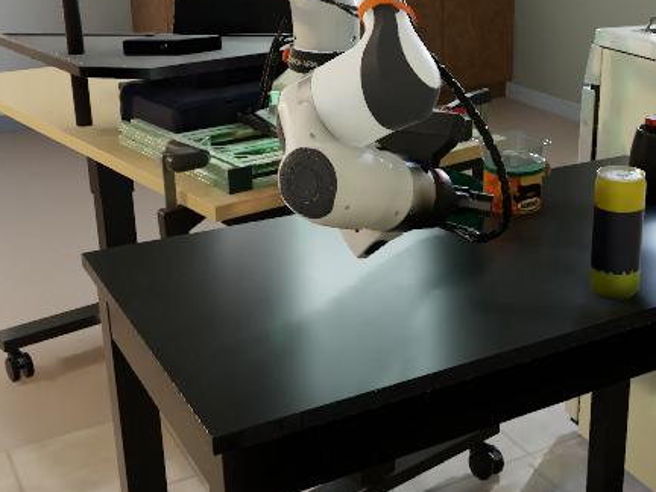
(1) Depth estimate for the yellow can at (623,237), please. Roughly is fine.
Solution: ~107 centimeters.
(2) Is the black box at (176,47) or the surface at (453,196) the nearer one?
Solution: The surface at (453,196).
(3) At what distance from the camera does the surface at (310,163) appear? Roughly is fine.
Solution: ~98 centimeters.
(4) is the camera less than 180 centimeters away from the surface at (350,254)
Reply YES or NO.
Solution: YES.
